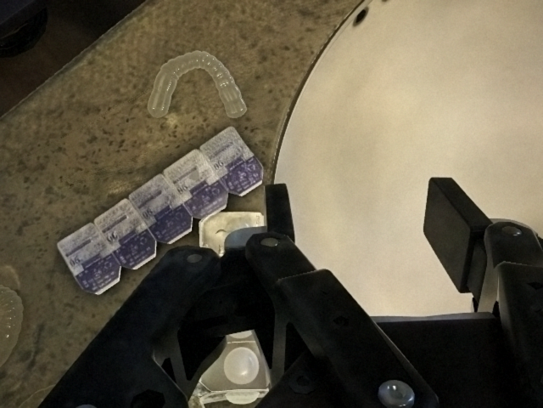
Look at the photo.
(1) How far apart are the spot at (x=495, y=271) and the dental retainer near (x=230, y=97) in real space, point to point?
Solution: 269 mm
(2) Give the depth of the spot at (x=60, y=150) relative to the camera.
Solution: 354 mm
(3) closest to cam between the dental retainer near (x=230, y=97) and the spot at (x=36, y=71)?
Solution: the dental retainer near (x=230, y=97)
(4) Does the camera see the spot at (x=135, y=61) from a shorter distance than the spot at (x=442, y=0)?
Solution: yes
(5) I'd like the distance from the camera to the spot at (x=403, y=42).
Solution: 452 mm
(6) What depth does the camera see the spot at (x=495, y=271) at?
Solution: 110 mm
